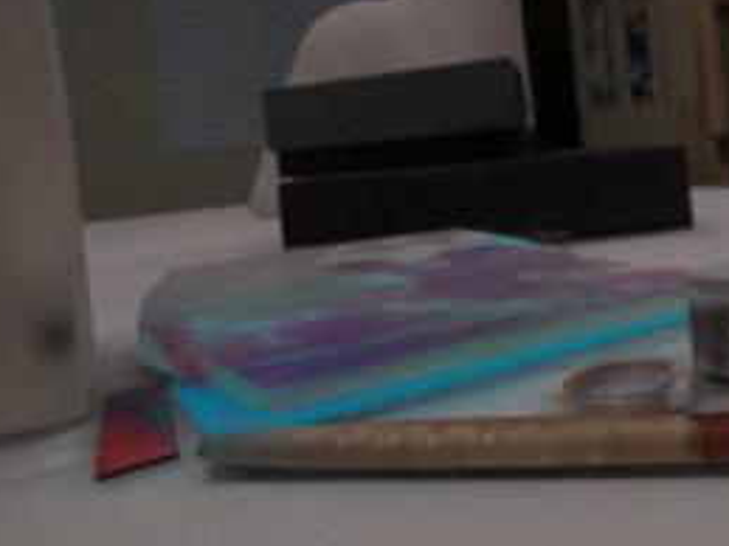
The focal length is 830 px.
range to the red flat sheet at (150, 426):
446 millimeters.
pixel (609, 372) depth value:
388 millimeters.
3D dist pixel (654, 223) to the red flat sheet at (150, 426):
628 millimeters.
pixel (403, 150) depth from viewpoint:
1098 millimeters.
